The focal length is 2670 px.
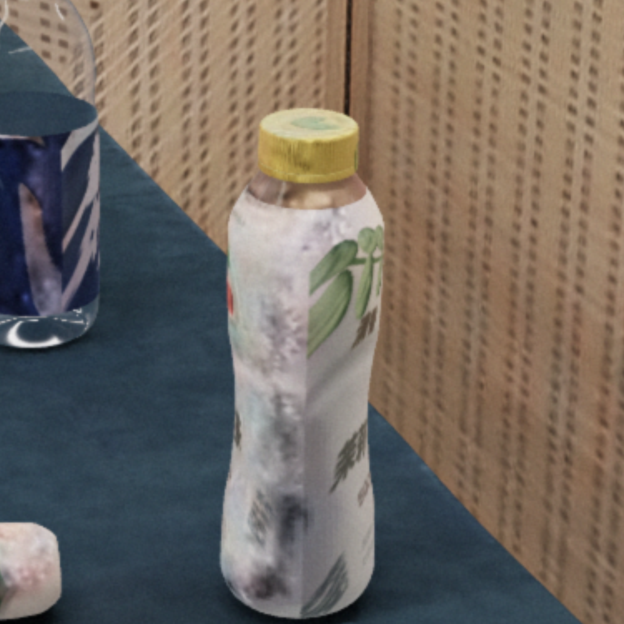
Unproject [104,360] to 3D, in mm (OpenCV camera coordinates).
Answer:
(-105, 24, 1355)

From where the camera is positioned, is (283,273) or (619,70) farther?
(619,70)

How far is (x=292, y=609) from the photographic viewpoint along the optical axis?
1.104 meters

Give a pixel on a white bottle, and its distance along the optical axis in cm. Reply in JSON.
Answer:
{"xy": [295, 481], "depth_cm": 108.3}

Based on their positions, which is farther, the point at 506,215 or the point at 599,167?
the point at 506,215

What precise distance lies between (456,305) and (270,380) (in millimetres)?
961

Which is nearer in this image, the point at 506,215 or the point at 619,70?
the point at 619,70

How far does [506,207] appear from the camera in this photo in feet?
6.323

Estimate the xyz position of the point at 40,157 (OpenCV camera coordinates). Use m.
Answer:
(-0.133, -0.076, 1.317)

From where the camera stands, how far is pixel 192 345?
54.13 inches

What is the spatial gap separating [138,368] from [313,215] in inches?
12.80

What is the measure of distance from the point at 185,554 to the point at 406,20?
0.923 m

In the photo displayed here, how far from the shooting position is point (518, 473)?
197.5cm

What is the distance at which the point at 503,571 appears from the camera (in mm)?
1157

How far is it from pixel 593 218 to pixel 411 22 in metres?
0.272

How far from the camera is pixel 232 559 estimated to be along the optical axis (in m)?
1.110

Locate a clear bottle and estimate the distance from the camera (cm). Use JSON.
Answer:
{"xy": [27, 237], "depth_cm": 133.3}

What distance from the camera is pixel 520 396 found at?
6.411 ft

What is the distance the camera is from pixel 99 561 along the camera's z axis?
1.159 meters
